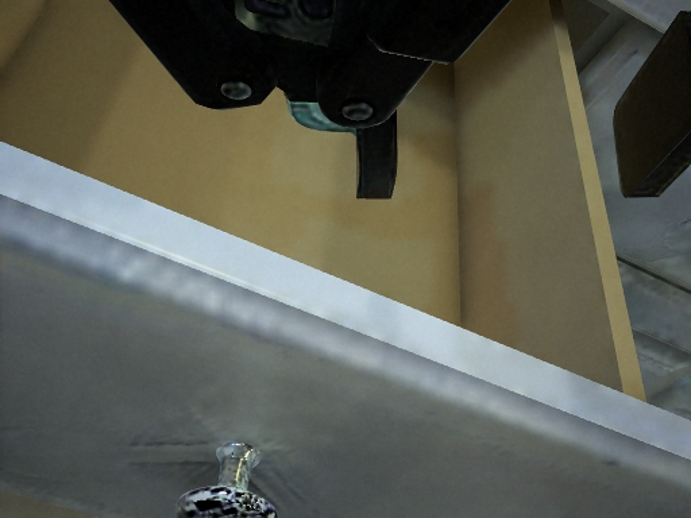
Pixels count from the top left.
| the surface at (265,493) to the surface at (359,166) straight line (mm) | 158 |
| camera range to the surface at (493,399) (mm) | 220 |
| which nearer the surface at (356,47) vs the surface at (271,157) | surface at (356,47) |
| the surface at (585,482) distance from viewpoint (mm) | 244 |
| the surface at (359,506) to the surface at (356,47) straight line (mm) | 200 |
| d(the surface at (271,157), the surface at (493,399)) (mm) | 243 |
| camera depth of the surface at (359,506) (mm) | 270 |
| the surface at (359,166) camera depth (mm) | 148 |
